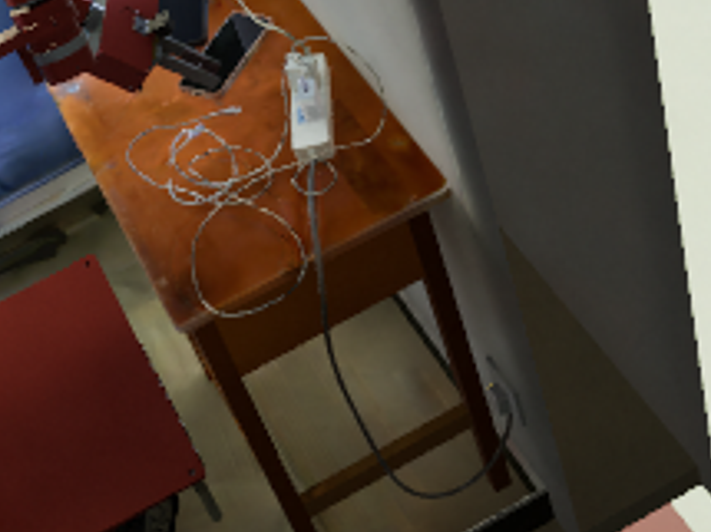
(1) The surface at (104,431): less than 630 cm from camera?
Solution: Yes.
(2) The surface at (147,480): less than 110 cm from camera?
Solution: No.
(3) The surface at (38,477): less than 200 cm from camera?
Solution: No.
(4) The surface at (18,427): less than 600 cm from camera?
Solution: Yes.
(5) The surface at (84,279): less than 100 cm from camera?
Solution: No.
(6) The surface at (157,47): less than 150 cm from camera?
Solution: No.
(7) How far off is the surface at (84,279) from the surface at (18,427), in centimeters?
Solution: 31 cm.
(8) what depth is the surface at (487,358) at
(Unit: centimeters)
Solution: 238 cm.
